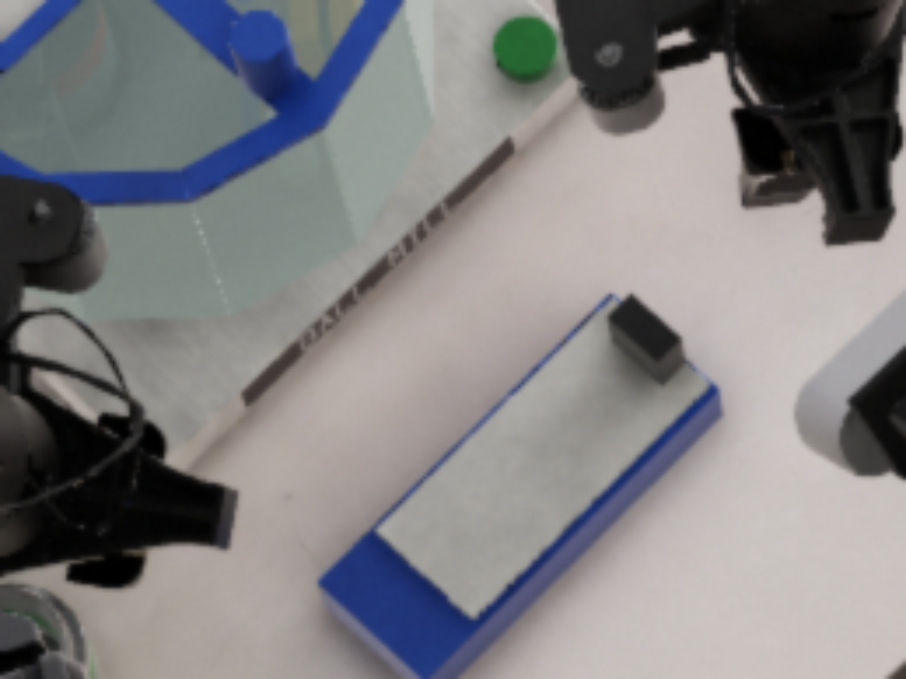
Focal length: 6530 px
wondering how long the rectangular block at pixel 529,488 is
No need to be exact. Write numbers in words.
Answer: fifteen centimetres
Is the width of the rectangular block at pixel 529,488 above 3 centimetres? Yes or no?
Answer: yes
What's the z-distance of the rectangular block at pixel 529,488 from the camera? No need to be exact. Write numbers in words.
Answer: two hundred nineteen centimetres
